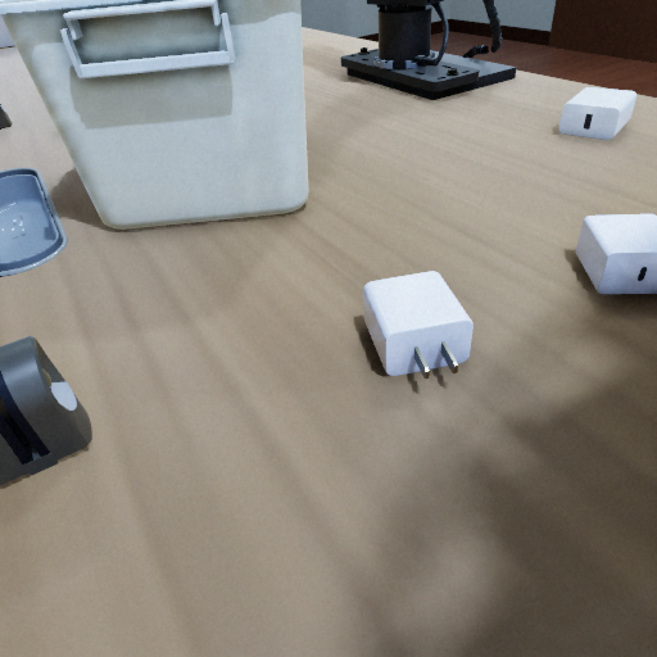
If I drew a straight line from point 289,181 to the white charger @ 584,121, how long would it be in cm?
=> About 27.7 cm
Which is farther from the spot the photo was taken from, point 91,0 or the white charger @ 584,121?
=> The white charger @ 584,121
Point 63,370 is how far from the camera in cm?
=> About 25.9 cm
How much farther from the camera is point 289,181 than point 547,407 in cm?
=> About 14.3 cm
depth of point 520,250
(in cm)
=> About 31.4 cm
